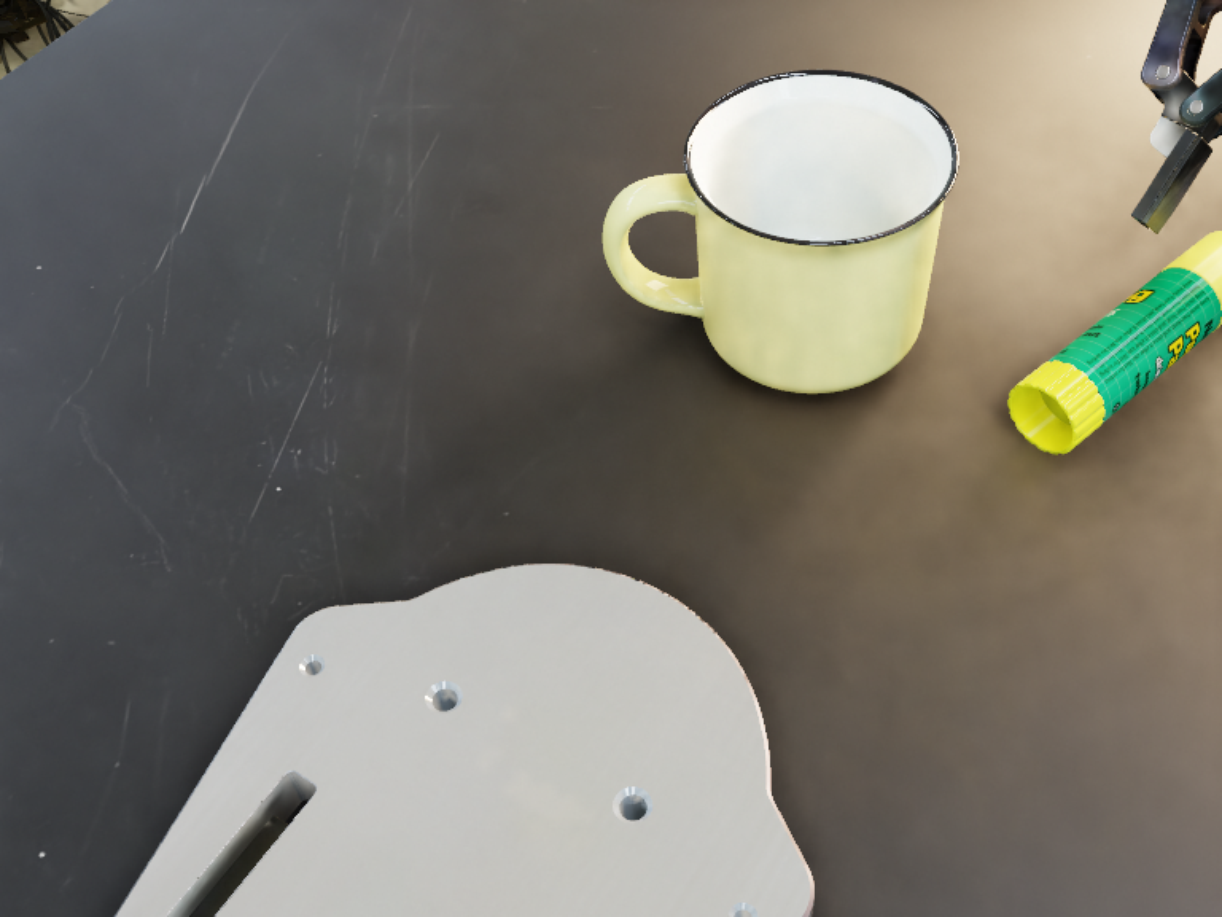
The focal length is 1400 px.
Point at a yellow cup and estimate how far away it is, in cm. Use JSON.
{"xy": [842, 252], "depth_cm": 47.0}
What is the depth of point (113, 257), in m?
0.617
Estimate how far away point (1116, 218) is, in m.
0.587
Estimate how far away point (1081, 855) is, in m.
0.416
